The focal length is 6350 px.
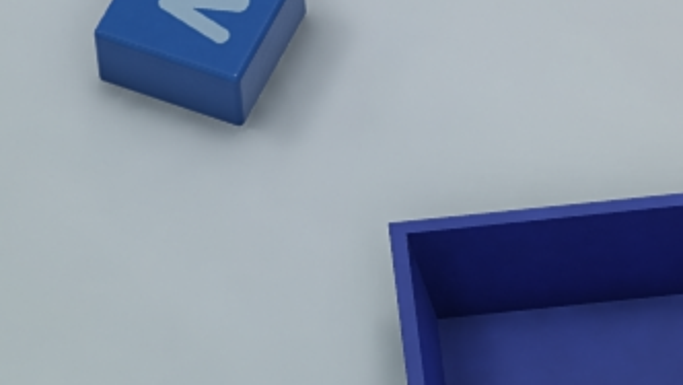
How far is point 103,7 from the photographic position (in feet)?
3.898

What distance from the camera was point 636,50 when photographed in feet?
3.861

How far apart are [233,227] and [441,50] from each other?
0.055m

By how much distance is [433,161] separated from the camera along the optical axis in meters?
1.164

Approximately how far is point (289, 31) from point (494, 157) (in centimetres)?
4.6

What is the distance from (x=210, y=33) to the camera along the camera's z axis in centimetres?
116.4

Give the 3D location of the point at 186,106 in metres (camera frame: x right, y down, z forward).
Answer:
(-0.029, -0.016, 1.171)

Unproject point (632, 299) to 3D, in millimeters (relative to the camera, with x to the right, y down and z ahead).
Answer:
(52, 19, 1139)

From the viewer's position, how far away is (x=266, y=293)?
1148 millimetres

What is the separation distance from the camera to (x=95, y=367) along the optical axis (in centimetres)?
114.0

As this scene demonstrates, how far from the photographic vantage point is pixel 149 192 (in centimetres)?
116.2

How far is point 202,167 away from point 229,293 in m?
0.029

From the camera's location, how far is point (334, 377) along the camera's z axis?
1.137 m

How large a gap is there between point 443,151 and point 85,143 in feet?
0.216
